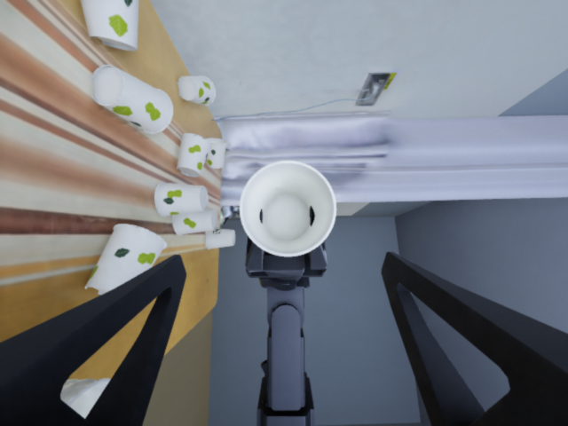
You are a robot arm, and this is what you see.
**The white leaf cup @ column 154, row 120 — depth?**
13.6 inches

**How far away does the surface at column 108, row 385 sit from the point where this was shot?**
3.1 inches

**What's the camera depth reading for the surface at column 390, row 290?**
4.1 inches

